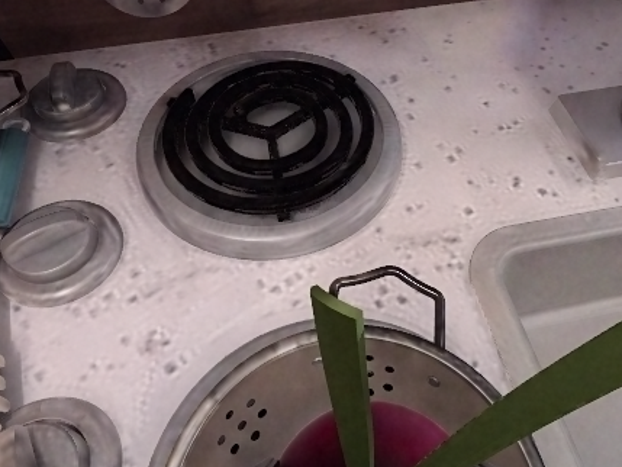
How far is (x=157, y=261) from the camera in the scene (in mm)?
225

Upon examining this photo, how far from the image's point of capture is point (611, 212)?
0.739ft

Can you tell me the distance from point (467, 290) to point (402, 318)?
0.032m

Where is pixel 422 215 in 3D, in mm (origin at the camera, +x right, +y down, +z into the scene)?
(54, -9, 232)

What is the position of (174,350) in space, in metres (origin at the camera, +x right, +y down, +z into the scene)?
(-0.054, 0.047, 0.201)

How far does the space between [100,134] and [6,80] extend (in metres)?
0.077

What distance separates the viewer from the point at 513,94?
27.6 cm

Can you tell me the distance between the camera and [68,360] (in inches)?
7.91

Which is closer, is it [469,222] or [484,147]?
[469,222]

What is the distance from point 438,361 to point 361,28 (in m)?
0.243

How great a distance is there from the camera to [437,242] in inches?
8.79

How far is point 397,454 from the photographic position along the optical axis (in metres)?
0.099

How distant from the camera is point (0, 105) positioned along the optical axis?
11.26 inches

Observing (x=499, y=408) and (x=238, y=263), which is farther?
(x=238, y=263)

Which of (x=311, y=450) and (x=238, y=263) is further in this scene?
(x=238, y=263)

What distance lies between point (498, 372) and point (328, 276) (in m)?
0.080

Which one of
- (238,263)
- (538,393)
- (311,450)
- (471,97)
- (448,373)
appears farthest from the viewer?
(471,97)

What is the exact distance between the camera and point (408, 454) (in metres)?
0.100

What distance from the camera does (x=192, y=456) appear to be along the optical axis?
127 mm

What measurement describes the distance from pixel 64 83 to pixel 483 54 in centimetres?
23.4

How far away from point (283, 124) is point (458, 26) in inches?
5.67

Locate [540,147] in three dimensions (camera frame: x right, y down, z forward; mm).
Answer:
(120, -45, 253)

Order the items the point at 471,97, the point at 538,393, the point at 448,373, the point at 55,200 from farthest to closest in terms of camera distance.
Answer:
the point at 471,97 → the point at 55,200 → the point at 448,373 → the point at 538,393
